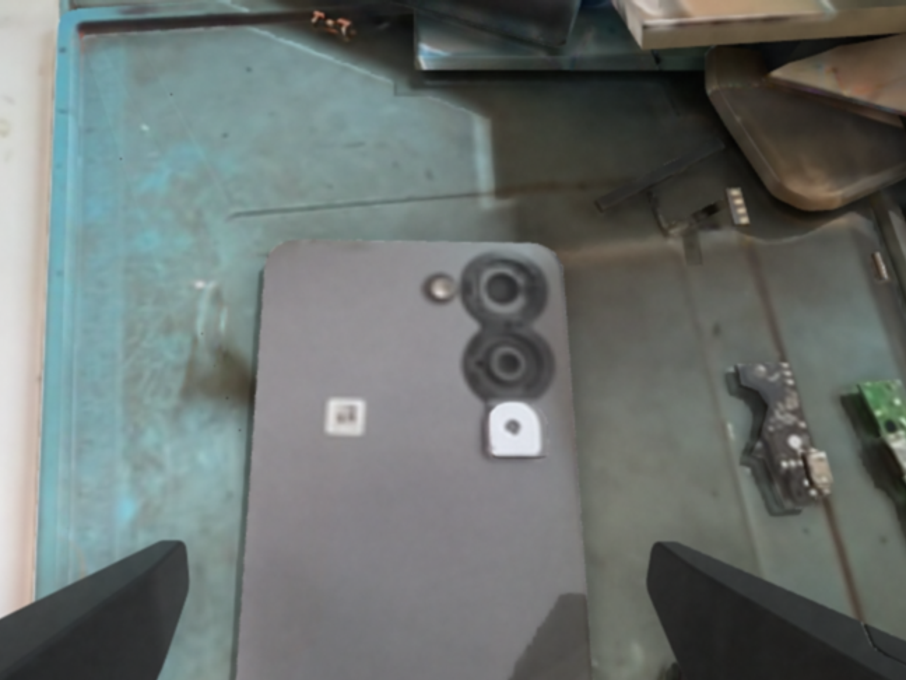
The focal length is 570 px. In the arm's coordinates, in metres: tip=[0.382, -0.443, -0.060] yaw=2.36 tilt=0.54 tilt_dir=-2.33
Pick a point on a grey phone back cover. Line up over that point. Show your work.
Grey phone back cover: pixel (379, 412)
Going straight down, the gripper lands at: (419, 565)
Offset right in the image ≈ -0.008 m
Offset up in the image ≈ 0.034 m
Image right, in the arm's axes = (cos(yaw), sin(yaw)) = (cos(2.36), sin(2.36)) = (-0.710, 0.704)
Image up, in the arm's axes = (-sin(yaw), cos(yaw)) = (-0.704, -0.710)
Move = offset right * image right + offset up * image up = -0.008 * (-0.710, 0.704) + 0.034 * (-0.704, -0.710) = (-0.018, -0.030) m
Target = tip + move = (0.382, -0.443) + (-0.018, -0.030) = (0.364, -0.473) m
Length of the move = sqrt((-0.018)^2 + (-0.030)^2) = 0.035 m
Lined up before the move (within 0.02 m)? 0.035 >= 0.02, so no
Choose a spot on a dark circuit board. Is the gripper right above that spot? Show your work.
Dark circuit board: pixel (785, 454)
Going straight down, the gripper lands at: (419, 565)
Offset right in the image ≈ 0.085 m
Offset up in the image ≈ 0.025 m
Image right, in the arm's axes = (cos(yaw), sin(yaw)) = (cos(2.36), sin(2.36)) = (-0.710, 0.704)
Image up, in the arm's axes = (-sin(yaw), cos(yaw)) = (-0.704, -0.710)
Move = offset right * image right + offset up * image up = 0.085 * (-0.710, 0.704) + 0.025 * (-0.704, -0.710) = (-0.078, 0.042) m
Target = tip + move = (0.382, -0.443) + (-0.078, 0.042) = (0.304, -0.401) m
Length of the move = sqrt((-0.078)^2 + 0.042^2) = 0.089 m
Lined up (within 0.02 m)? 0.089 >= 0.02, so no
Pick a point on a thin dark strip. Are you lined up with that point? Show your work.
Thin dark strip: pixel (642, 182)
Going straight down, the gripper lands at: (419, 565)
Offset right in the image ≈ 0.058 m
Offset up in the image ≈ 0.096 m
Image right, in the arm's axes = (cos(yaw), sin(yaw)) = (cos(2.36), sin(2.36)) = (-0.710, 0.704)
Image up, in the arm's axes = (-sin(yaw), cos(yaw)) = (-0.704, -0.710)
Move = offset right * image right + offset up * image up = 0.058 * (-0.710, 0.704) + 0.096 * (-0.704, -0.710) = (-0.109, -0.027) m
Target = tip + move = (0.382, -0.443) + (-0.109, -0.027) = (0.273, -0.470) m
Length of the move = sqrt((-0.109)^2 + (-0.027)^2) = 0.112 m
Lined up (within 0.02 m)? 0.112 >= 0.02, so no
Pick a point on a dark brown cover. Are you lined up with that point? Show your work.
Dark brown cover: pixel (835, 157)
Going straight down, the gripper lands at: (419, 565)
Offset right in the image ≈ 0.107 m
Offset up in the image ≈ 0.101 m
Image right, in the arm's axes = (cos(yaw), sin(yaw)) = (cos(2.36), sin(2.36)) = (-0.710, 0.704)
Image up, in the arm's axes = (-sin(yaw), cos(yaw)) = (-0.704, -0.710)
Move = offset right * image right + offset up * image up = 0.107 * (-0.710, 0.704) + 0.101 * (-0.704, -0.710) = (-0.147, 0.004) m
Target = tip + move = (0.382, -0.443) + (-0.147, 0.004) = (0.235, -0.439) m
Length of the move = sqrt((-0.147)^2 + 0.004^2) = 0.147 m
Lined up (within 0.02 m)? 0.147 >= 0.02, so no
